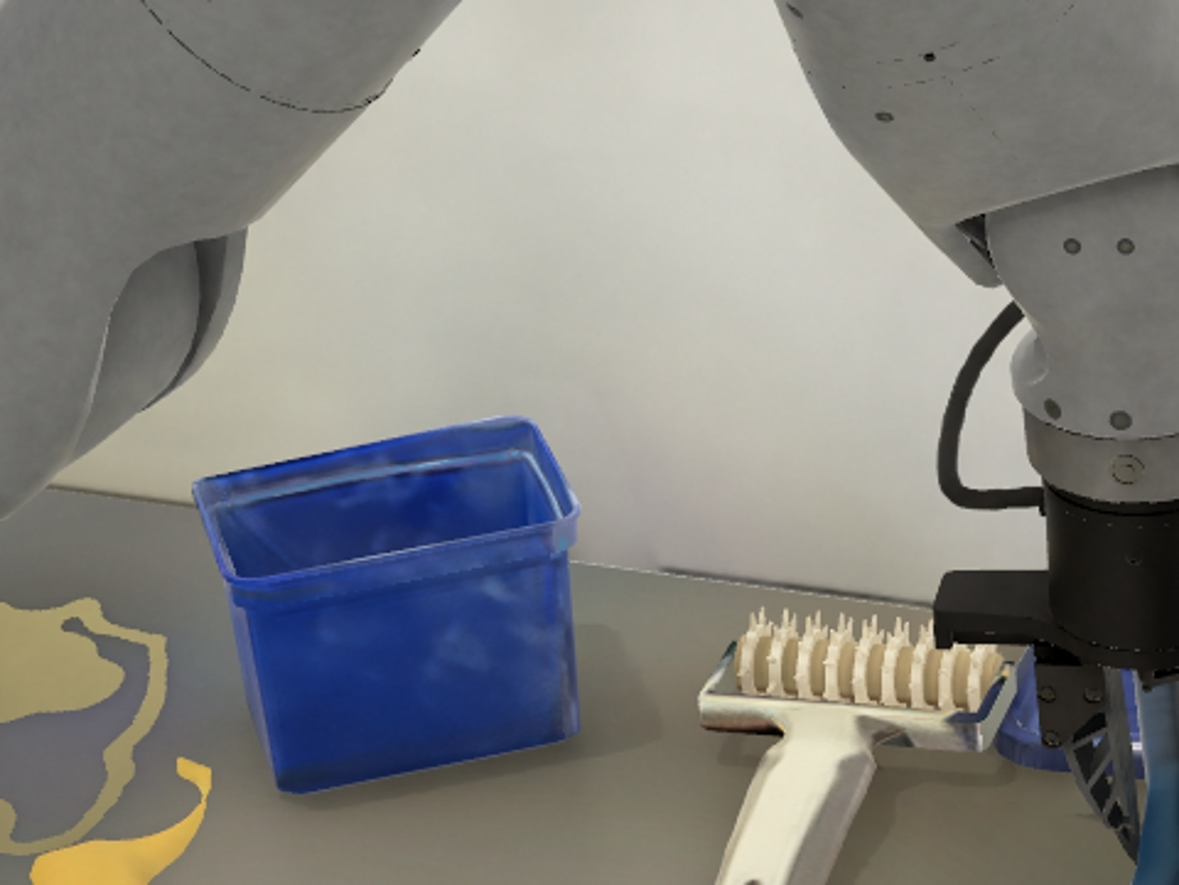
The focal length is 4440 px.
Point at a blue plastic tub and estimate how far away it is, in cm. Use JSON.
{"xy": [460, 623], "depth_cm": 176.2}
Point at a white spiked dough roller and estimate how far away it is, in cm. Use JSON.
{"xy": [784, 805], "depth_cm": 169.8}
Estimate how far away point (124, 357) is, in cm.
123.3
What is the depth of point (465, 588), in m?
1.755
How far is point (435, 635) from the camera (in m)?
1.761
